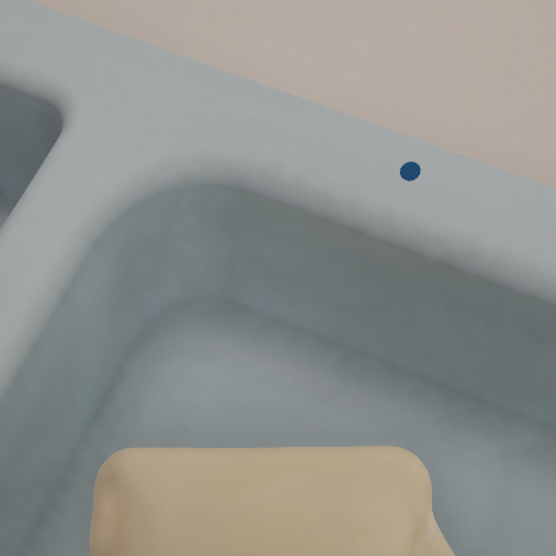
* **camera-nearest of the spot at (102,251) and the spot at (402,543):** The spot at (402,543)
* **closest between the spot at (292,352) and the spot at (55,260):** The spot at (55,260)
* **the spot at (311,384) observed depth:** 9.0 inches
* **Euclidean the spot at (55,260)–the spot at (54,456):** 1.9 inches
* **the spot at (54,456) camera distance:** 7.7 inches
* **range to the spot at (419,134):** 12.4 inches
